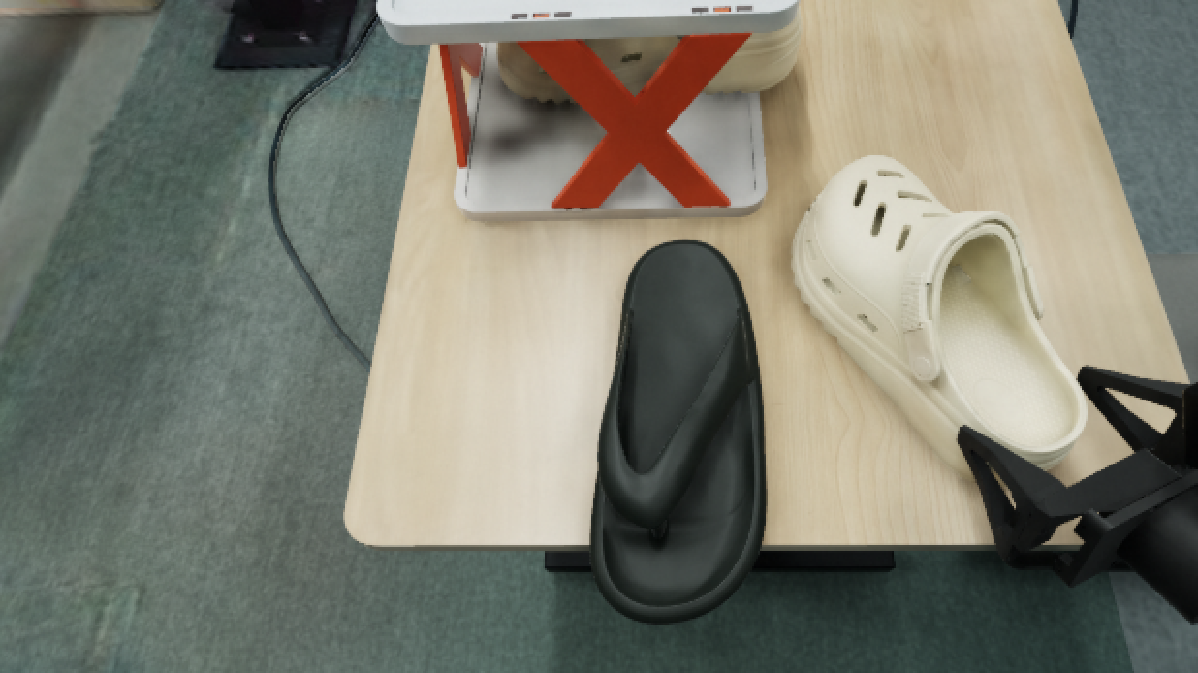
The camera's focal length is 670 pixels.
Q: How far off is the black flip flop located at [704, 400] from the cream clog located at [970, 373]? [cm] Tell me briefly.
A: Somewhere around 18.7 cm.
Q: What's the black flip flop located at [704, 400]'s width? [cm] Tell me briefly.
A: The black flip flop located at [704, 400]: about 11.3 cm.
